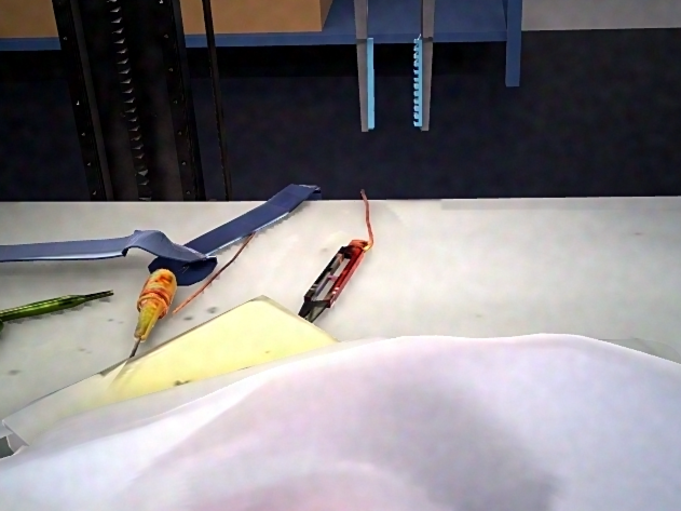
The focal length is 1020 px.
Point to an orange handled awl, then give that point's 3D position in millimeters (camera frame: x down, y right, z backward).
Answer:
(160, 287), at (19, -107, -600)

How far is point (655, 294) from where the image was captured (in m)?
0.600

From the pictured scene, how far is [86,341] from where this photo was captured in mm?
586

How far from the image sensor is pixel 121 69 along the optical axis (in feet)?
3.930

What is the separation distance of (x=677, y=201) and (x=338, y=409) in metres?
0.404

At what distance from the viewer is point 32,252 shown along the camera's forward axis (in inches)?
25.13

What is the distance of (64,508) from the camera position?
0.420m

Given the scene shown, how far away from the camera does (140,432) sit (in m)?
0.454

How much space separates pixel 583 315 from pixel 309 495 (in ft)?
0.897

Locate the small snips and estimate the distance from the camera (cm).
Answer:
[308, 310], 59.8 cm

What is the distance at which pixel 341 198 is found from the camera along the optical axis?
8.197ft

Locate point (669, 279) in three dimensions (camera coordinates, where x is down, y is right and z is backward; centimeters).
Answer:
(1.4, 19.9, -61.4)

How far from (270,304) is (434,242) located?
0.466 ft

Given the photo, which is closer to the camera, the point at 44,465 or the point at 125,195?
the point at 44,465

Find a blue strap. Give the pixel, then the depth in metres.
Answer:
(231, 232), 0.686 metres

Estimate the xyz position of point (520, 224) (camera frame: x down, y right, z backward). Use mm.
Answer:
(-21, 122, -684)

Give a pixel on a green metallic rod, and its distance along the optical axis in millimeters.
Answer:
(3, 315), 602 millimeters

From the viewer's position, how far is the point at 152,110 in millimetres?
1253

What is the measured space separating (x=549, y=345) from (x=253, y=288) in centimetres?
24.6

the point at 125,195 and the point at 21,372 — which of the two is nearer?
the point at 21,372

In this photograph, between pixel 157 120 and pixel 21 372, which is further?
pixel 157 120
